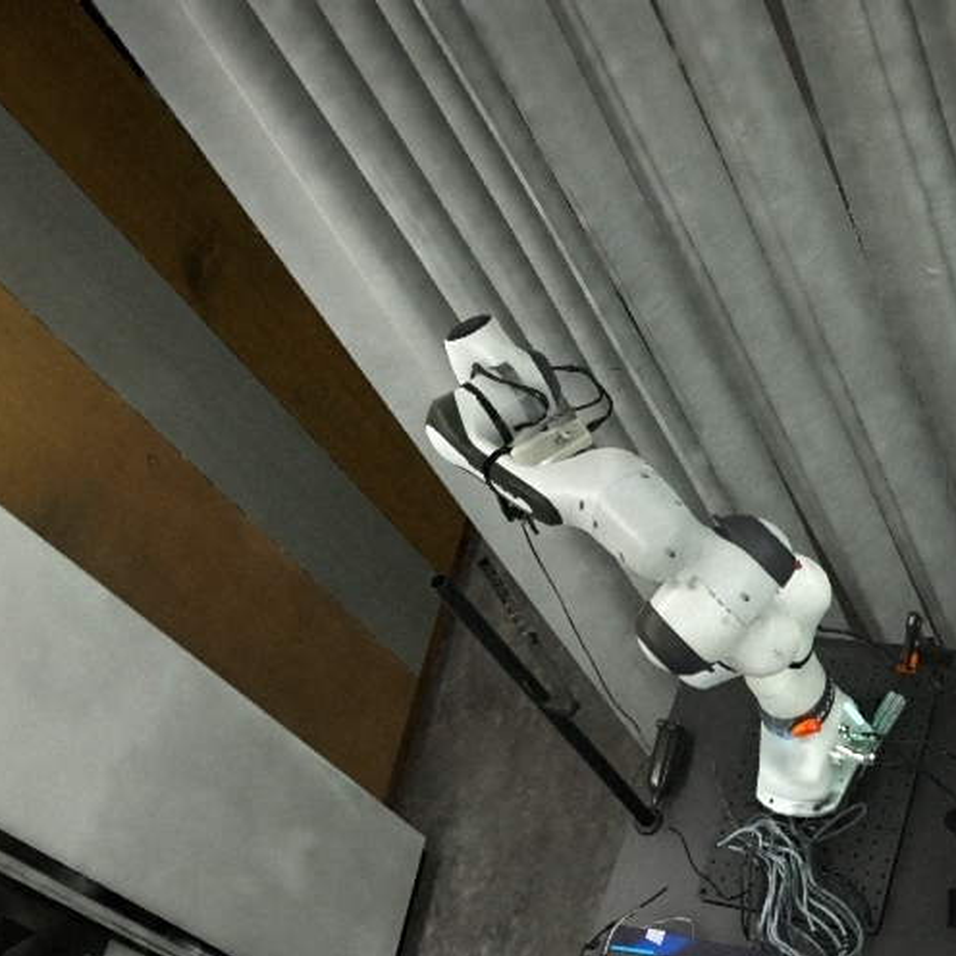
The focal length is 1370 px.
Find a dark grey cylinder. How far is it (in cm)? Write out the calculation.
Pixel: (667, 741)
Opposite edges: (658, 803), (672, 723)
Apparent size = √((672 - 658)² + (803 - 723)²) = 81 px
Real size ≈ 13.8 cm
Depth = focal length · real size / apparent size = 1370 · 13.8 / 81 = 233.4 cm
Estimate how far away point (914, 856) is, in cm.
208.3
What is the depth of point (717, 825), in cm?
222.9
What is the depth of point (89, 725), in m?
2.44
